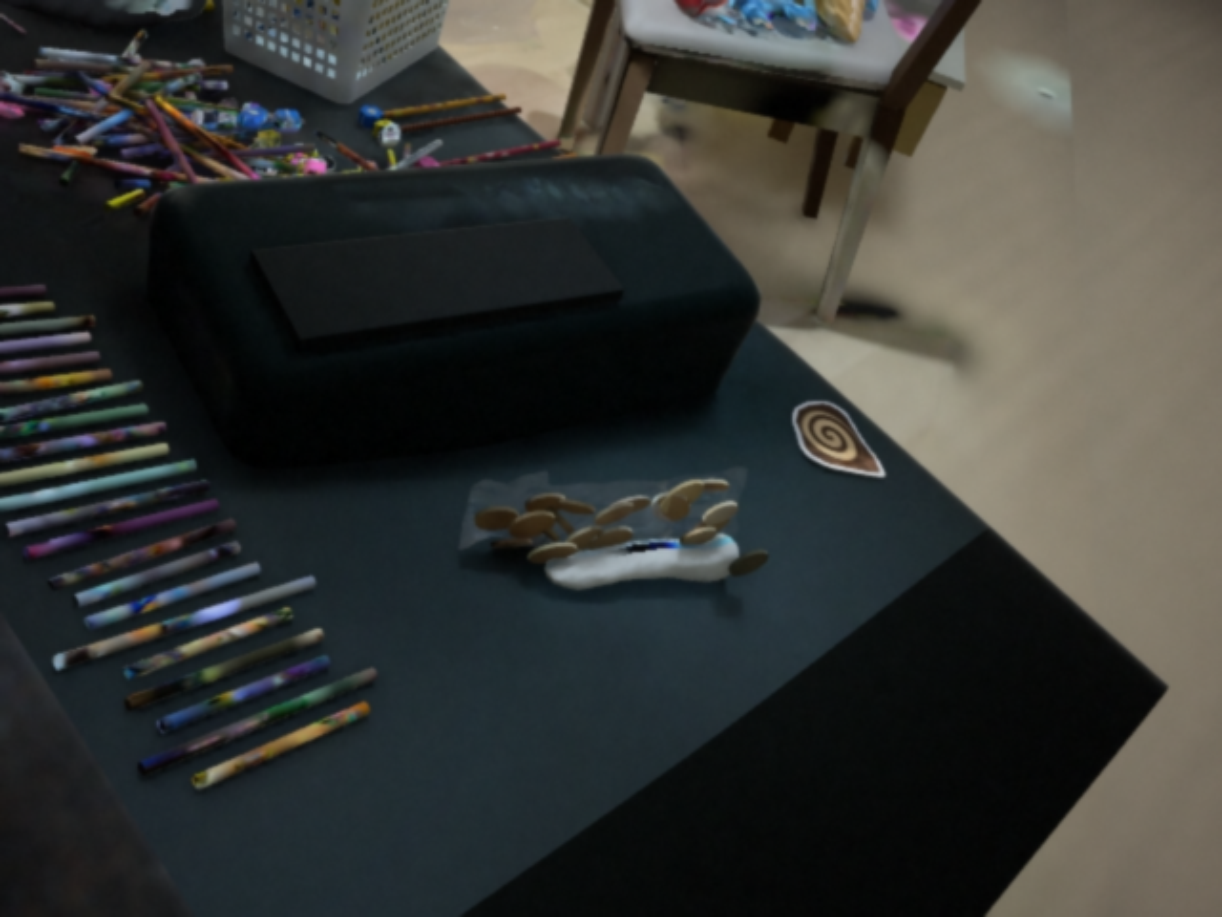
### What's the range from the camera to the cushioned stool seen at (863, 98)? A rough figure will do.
Around 1.58 m.

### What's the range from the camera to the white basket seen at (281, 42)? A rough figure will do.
Around 1.17 m.

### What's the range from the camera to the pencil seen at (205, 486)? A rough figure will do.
Around 0.74 m.

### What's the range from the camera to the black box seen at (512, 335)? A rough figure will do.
Around 0.83 m.

